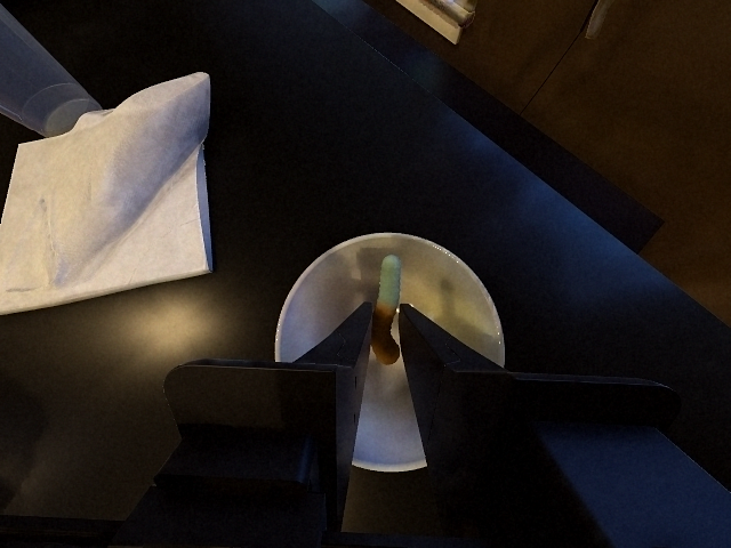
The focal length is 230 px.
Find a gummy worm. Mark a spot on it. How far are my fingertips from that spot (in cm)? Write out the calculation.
Where the fingertips would meet: at (382, 313), depth: about 11.2 cm
Gummy worm: at (391, 277), depth: about 10.1 cm
Forward = object depth - fingertip depth = 10.1 - 11.2 = -1.1 cm
Right of the fingertips: about 0.3 cm
Down from the fingertips: about -1.7 cm
Distance = sqrt(forward^2 + right^2 + down^2) = sqrt((-1.1)^2 + 0.3^2 + (-1.7)^2) = 2.0 cm
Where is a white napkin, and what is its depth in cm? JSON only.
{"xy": [123, 231], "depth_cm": 18.7}
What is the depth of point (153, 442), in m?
0.157
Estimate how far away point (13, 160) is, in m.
0.219
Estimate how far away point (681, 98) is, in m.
0.480
